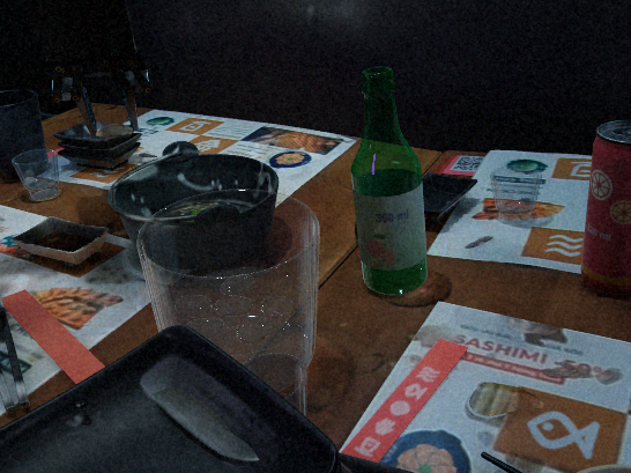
Which is the far one, the red chopstick sleeve at 29,313 or the red can at 630,184?
The red chopstick sleeve is further.

Quick one: depth of the black rectangular dish at 98,162? A rough figure will do.
Looks like 35 inches.

Estimate how far from the lens the point at 149,379 is. A rough figure will do.
I'd say 14 inches.

What's the distance to the sauce dish at 81,242 from the camera position? A rough figure will do.
Depth: 27 inches.

Compute the depth of the green glass bottle at 378,175 in camera coordinates. A rough figure will do.
Roughly 22 inches.

Distance of the red chopstick sleeve at 29,313 relative to the point at 428,71? A rough figure will do.
I get 45 inches.

